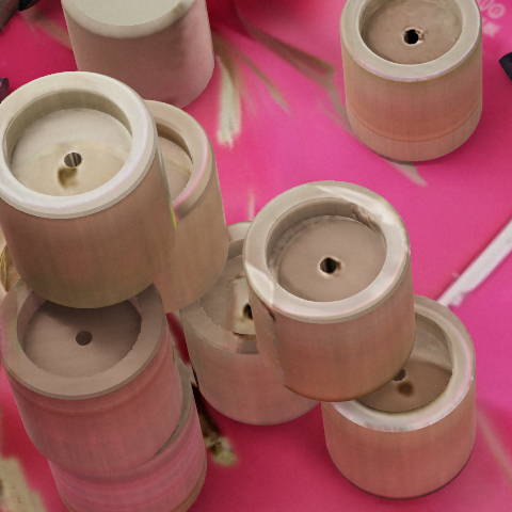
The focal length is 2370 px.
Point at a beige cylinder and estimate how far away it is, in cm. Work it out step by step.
Position in the image: (438, 90)
Opposite edges: (344, 80), (481, 80)
Size in the image = 481 − 344 = 137 px
Physical size ≈ 12.0 cm
Distance from the camera = focal length × physical size ÷ size in the image = 2370 × 12.0 ÷ 137 = 207.6 cm
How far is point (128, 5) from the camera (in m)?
2.059
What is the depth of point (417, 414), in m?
1.842
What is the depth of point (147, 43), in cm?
205.9
